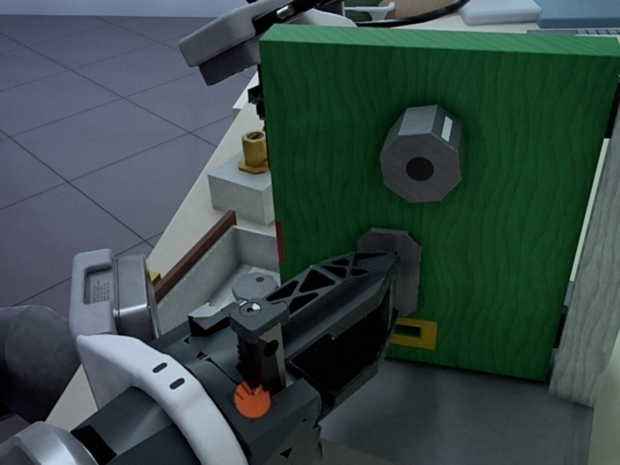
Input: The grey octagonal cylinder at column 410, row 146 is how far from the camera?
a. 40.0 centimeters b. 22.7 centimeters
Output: b
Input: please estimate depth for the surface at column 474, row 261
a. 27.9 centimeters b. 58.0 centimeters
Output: a
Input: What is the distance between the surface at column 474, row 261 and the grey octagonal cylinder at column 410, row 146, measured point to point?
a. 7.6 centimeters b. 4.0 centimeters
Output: a
